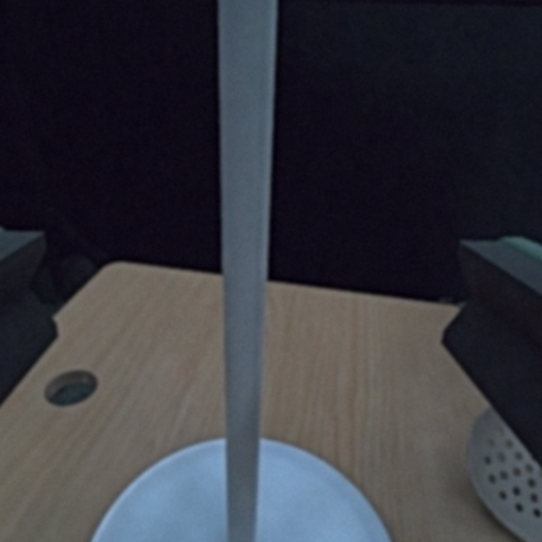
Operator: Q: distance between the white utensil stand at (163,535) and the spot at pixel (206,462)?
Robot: 66 mm
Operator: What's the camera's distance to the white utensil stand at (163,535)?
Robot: 312 mm
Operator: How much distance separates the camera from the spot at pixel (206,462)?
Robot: 367 mm
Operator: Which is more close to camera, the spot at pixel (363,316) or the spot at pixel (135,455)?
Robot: the spot at pixel (135,455)
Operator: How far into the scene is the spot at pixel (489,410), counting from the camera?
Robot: 376 mm
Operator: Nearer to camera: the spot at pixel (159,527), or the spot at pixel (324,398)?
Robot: the spot at pixel (159,527)
